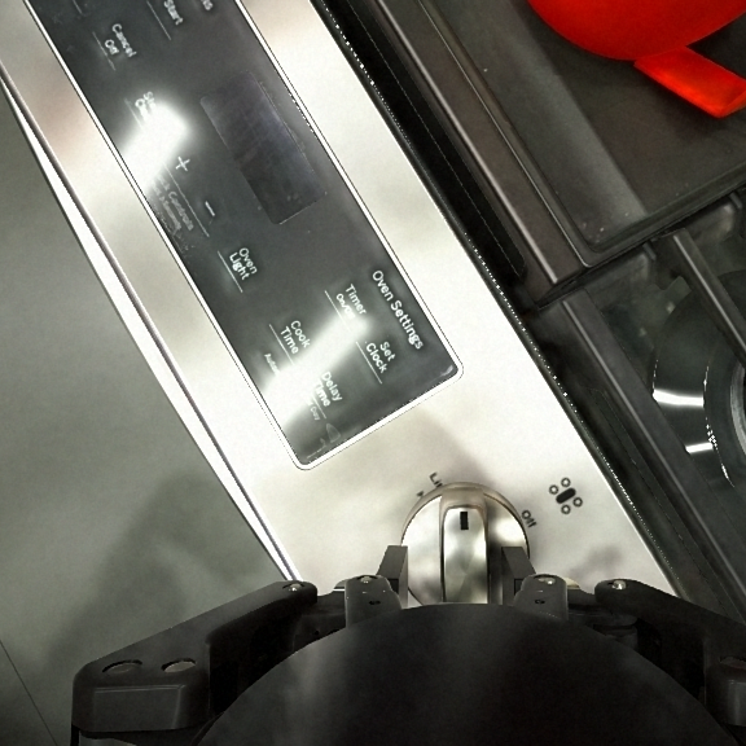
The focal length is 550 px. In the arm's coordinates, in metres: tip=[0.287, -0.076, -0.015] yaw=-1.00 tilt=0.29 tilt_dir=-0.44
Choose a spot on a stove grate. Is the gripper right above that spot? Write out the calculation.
Stove grate: at (583, 349)
Where the gripper would land: (446, 567)
Gap right in the image ≈ 0.052 m
Gap up in the image ≈ 0.082 m
Image right, in the arm's axes = (cos(yaw), sin(yaw)) = (cos(-1.00), sin(-1.00)) = (0.540, -0.841)
Image up, in the arm's axes = (-sin(yaw), cos(yaw)) = (0.841, 0.540)
Move = gap right × image right + gap up × image up = 0.052 × (0.540, -0.841) + 0.082 × (0.841, 0.540) = (0.097, 0.001) m
New position = tip + move = (0.287, -0.076) + (0.097, 0.001) = (0.384, -0.075) m
Distance to move = √(0.097² + 0.001²) = 0.097 m
Lined up (within 0.02 m)? 0.097 ≥ 0.02, so no
